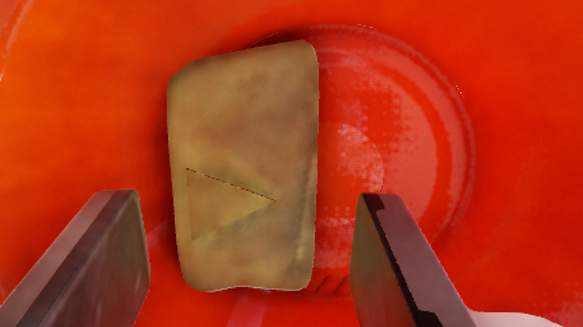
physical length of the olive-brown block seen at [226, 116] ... 0.062 m
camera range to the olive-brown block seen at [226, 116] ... 0.099 m
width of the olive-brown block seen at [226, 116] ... 0.036 m
